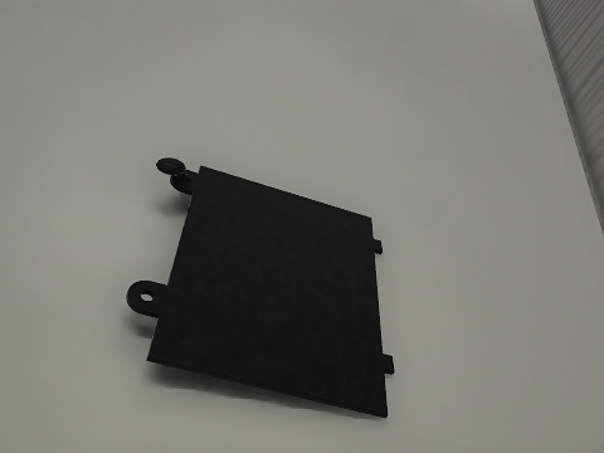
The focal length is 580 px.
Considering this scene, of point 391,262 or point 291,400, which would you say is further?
point 391,262

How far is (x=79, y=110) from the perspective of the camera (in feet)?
0.51

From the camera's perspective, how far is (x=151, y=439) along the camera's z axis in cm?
9.6

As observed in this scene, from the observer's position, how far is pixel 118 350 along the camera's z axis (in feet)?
0.35

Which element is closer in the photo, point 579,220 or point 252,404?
point 252,404

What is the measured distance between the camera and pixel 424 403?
11.8 cm

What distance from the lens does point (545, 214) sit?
0.617ft

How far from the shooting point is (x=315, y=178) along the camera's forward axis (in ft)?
0.54

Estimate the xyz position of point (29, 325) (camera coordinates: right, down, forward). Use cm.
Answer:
(-4.9, 1.8, 10.4)

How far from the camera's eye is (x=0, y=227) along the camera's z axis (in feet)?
0.39

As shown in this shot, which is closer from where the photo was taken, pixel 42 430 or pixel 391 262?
pixel 42 430

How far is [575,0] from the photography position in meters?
0.33

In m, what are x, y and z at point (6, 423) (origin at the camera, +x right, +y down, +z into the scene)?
(-0.046, 0.031, 0.091)

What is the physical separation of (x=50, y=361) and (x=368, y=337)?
62 mm

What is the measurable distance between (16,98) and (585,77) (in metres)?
0.24

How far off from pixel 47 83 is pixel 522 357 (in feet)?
0.46

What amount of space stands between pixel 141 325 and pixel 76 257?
0.069 ft
